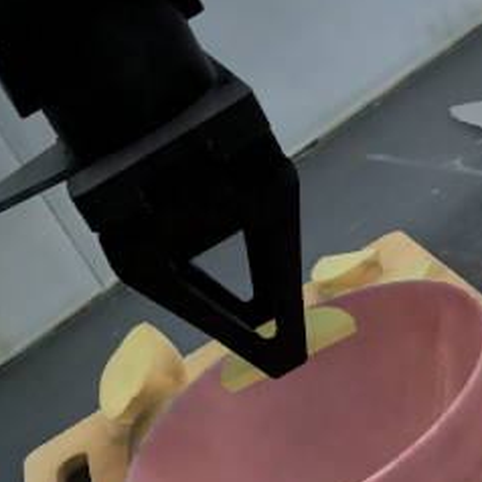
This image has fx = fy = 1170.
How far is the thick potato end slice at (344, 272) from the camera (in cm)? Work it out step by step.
Real span ≈ 3.9 cm
Edge pixels: (314, 280), (382, 263)
Apparent span = √((382 − 314)² + (280 − 263)²) = 70 px
Distance = focal length × real span ÷ apparent span = 1170 × 3.9 ÷ 70 = 65.2 cm
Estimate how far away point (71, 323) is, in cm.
88.5
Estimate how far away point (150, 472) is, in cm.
46.1
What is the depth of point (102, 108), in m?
0.369
